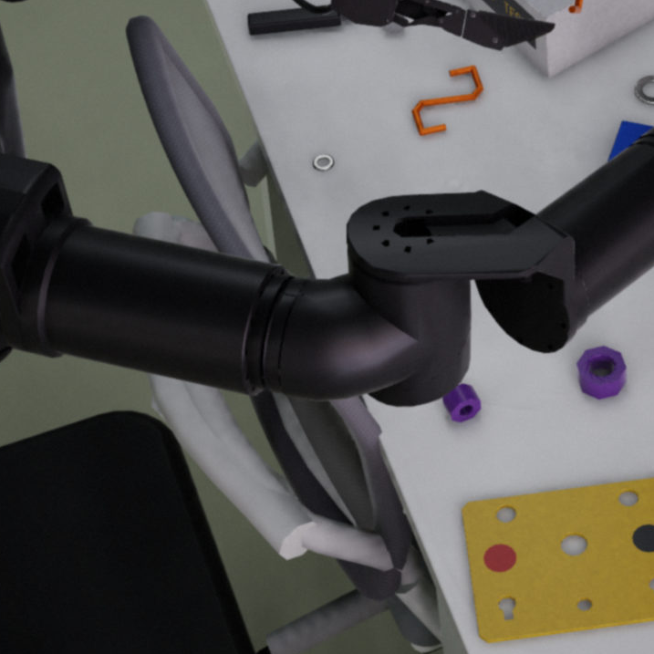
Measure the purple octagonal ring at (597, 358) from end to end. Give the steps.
Actual size ≈ 4.4 cm
Edges: (595, 347), (607, 397)
Size in the image = √((607 - 595)² + (397 - 347)²) = 51 px
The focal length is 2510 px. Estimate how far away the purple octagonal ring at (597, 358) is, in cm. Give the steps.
Depth = focal length × actual size / size in the image = 2510 × 4.4 / 51 = 216.5 cm
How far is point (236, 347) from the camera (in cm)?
156.1
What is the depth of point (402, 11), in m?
2.10
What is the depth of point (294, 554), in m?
2.18
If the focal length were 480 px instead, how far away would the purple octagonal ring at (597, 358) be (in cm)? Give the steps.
Depth = focal length × actual size / size in the image = 480 × 4.4 / 51 = 41.4 cm
